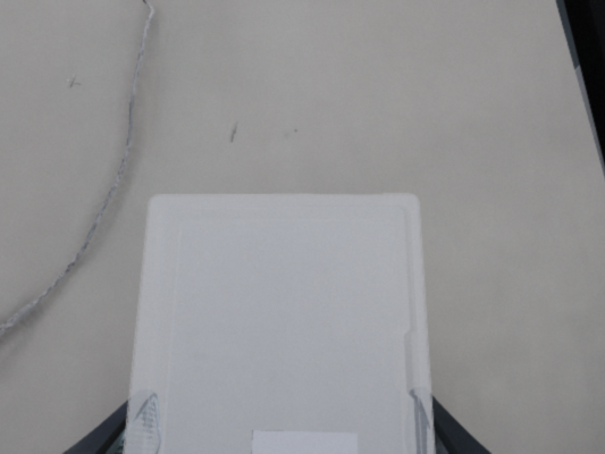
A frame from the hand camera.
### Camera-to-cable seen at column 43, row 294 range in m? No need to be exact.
Roughly 0.21 meters from the viewpoint.

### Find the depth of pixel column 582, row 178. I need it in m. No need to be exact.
Roughly 0.24 meters from the viewpoint.

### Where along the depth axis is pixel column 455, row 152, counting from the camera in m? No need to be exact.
Estimated at 0.24 meters.

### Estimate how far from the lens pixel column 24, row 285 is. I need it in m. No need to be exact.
About 0.22 meters from the camera.

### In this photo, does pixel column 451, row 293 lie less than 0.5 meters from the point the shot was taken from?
Yes.

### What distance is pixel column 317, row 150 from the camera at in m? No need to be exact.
The depth is 0.24 meters.

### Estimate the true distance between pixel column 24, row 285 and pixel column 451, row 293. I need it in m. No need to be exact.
The distance is about 0.23 meters.

